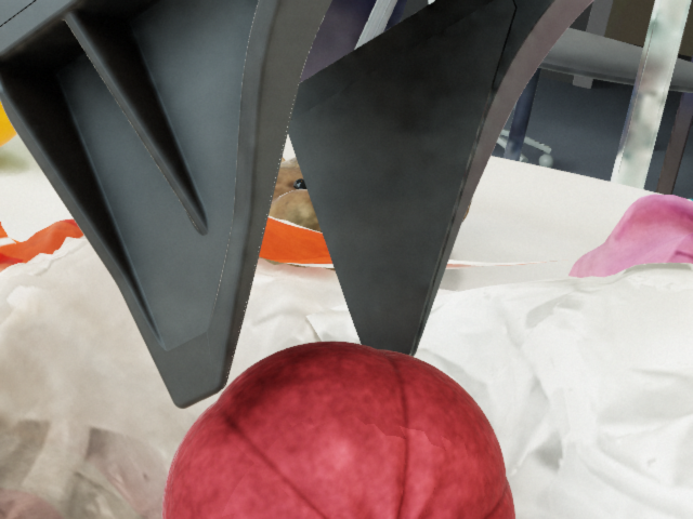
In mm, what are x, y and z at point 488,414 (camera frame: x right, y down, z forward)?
(37, 41, 359)

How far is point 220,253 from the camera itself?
10.45 inches

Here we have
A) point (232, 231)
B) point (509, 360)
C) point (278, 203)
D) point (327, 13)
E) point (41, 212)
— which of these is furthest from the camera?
point (327, 13)

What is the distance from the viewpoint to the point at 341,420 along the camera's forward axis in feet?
0.91

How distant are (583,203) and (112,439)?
596 millimetres

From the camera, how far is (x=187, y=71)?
0.873ft

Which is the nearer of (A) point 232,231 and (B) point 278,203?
(A) point 232,231

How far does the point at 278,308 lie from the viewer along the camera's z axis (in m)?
0.39

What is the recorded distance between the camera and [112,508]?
13.15 inches

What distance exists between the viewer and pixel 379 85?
0.34m

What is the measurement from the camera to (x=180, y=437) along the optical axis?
1.185 feet

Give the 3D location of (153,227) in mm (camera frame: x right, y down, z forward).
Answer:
(-38, -6, 273)

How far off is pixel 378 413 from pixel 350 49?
1.54 meters

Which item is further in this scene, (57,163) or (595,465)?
(595,465)

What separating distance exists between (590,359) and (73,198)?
0.14 m

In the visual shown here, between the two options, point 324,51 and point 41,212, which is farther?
point 324,51

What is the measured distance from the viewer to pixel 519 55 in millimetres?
325

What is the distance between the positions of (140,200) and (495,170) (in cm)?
69.3

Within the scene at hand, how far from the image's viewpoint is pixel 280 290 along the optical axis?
0.39 metres

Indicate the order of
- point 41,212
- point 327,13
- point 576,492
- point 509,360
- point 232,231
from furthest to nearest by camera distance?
point 327,13 > point 41,212 > point 509,360 > point 576,492 > point 232,231

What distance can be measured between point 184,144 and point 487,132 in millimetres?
91

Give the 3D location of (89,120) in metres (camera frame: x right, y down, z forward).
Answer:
(-0.052, -0.028, 0.279)

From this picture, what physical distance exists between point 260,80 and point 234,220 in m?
0.03
